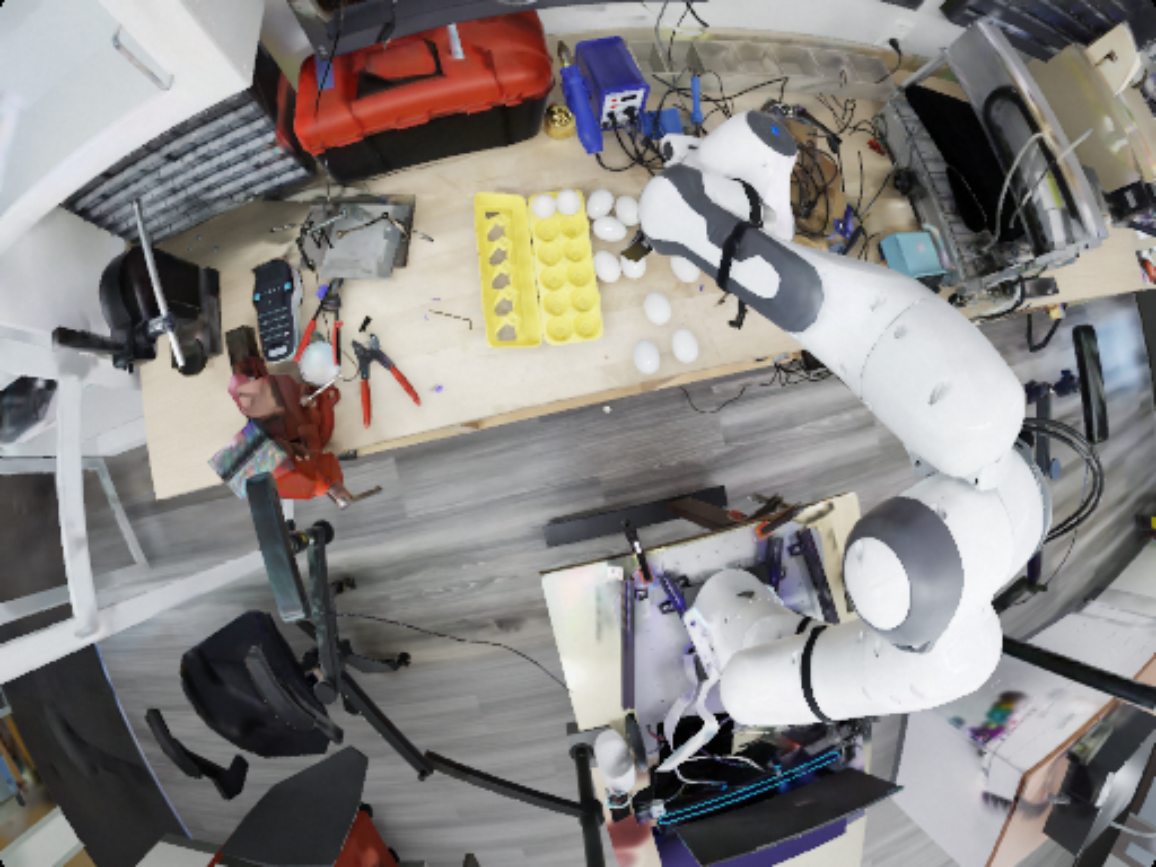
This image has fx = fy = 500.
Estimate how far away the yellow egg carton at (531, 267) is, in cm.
88.7
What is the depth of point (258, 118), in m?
0.605
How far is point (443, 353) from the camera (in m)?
0.858
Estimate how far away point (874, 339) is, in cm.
30.7
